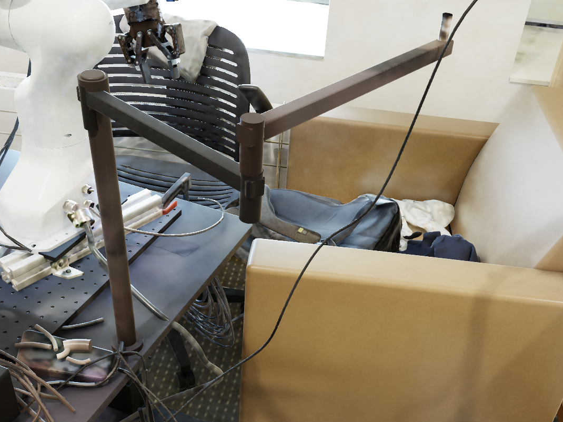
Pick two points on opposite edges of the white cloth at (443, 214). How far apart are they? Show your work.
True span ≈ 7.7 cm
Edge pixels: (435, 199), (449, 223)
Span in pixels = √((449 - 435)² + (223 - 199)²) = 28 px
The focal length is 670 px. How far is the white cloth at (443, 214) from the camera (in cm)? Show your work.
Depth = focal length × true span / span in pixels = 670 × 7.7 / 28 = 184.2 cm
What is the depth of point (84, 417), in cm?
90.5
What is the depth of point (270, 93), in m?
2.030
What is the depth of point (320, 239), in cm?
155.0
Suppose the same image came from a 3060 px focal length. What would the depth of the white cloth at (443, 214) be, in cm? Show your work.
Depth = focal length × true span / span in pixels = 3060 × 7.7 / 28 = 841.5 cm
